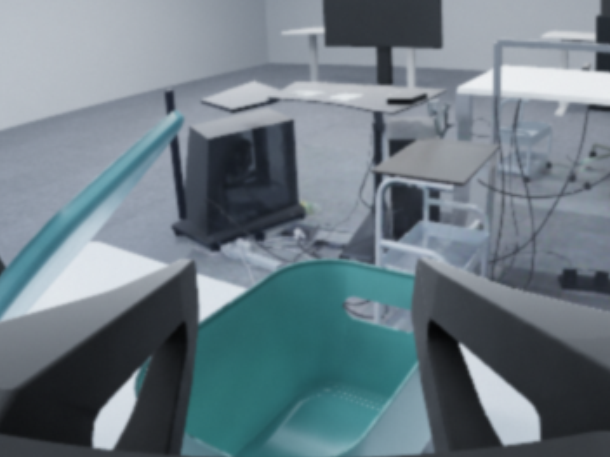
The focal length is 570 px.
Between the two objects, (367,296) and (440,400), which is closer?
(440,400)

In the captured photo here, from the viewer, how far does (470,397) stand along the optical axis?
9.9 cm

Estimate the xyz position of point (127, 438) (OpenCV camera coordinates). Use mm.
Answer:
(-30, 37, 92)

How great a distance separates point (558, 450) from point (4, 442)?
4.1 centimetres

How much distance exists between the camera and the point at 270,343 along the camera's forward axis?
0.52 metres

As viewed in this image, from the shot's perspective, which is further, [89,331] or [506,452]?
[89,331]

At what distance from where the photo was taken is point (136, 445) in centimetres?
9.2

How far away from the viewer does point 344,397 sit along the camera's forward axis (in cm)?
56.2

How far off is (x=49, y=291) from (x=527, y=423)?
26.00 inches

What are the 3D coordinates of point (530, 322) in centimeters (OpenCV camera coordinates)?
(2.7, 1.2, 6.5)

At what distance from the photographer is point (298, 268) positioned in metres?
0.53

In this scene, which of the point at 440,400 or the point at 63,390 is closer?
the point at 63,390

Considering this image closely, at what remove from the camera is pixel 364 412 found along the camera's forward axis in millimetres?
538

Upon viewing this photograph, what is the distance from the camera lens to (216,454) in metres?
0.31

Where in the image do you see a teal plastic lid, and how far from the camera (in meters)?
[99, 198], 0.274 meters

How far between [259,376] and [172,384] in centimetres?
42.2

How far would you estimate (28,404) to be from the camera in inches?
1.75
